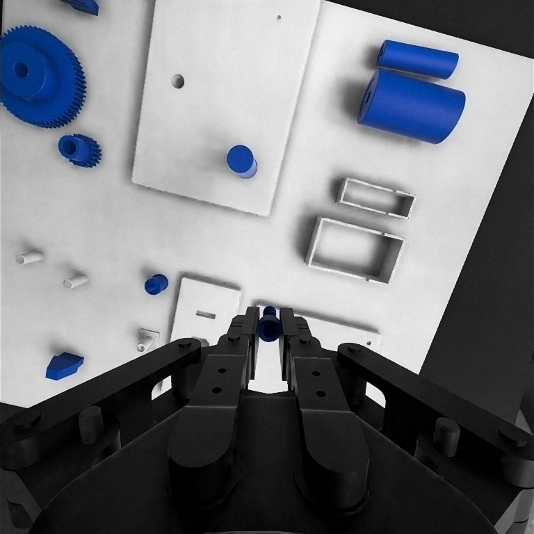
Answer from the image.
100 mm forward along the gripper axis — would that still leave it short of the thin blue rod at pixel (414, 54)?
=> Nope.
Gripper needs to face the large blue gear at pixel (47, 85). What's the shift across and up/down?
=> Needs 153 mm left and 146 mm up to point at the large blue gear at pixel (47, 85).
Tell me how to nudge the arm so it's aiming right at the thin blue rod at pixel (414, 54).
=> Move the gripper 96 mm right and 164 mm up.
Camera frame question: should the TCP go up or down to point at the blue cylinder at pixel (248, 167)?
=> Up, toward the blue cylinder at pixel (248, 167).
so is the blue cylinder at pixel (248, 167) left of the tool tip or what
=> Yep.
my fingertips and the thick blue cylinder at pixel (435, 102): how far apart?
=> About 174 mm straight-line.
